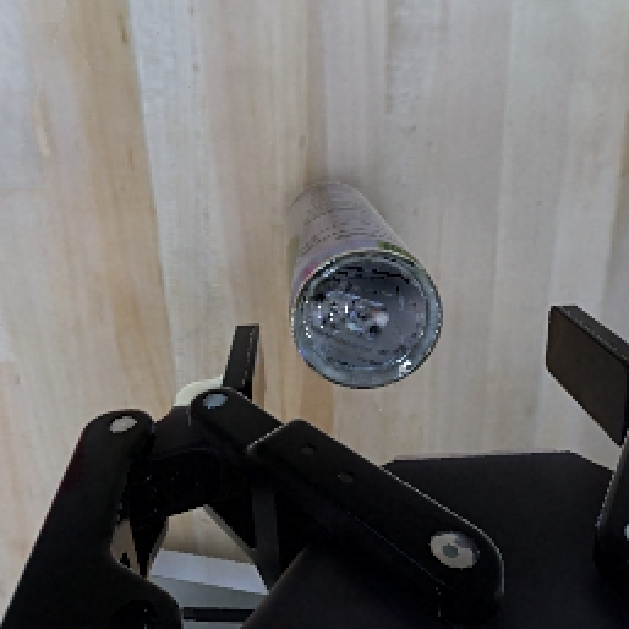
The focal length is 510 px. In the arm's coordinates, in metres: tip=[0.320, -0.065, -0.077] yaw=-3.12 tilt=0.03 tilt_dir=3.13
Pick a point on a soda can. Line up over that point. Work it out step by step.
Soda can: at (387, 314)
Spot straight below the gripper: (388, 313)
Gap right in the image ≈ 0.000 m
Gap up in the image ≈ 0.000 m
Image right, in the arm's axes = (cos(yaw), sin(yaw)) = (cos(-3.12), sin(-3.12)) = (-1.000, -0.022)
Image up, in the arm's axes = (-sin(yaw), cos(yaw)) = (0.022, -1.000)
Move = gap right × image right + gap up × image up = 0.000 × (-1.000, -0.022) + 0.000 × (0.022, -1.000) = (0.000, 0.000) m
Target = tip + move = (0.320, -0.065) + (0.000, 0.000) = (0.320, -0.065) m
Distance to move = √(0.000² + 0.000²) = 0.000 m
Lined up to begin with (within 0.02 m)? 0.000 < 0.02, so yes
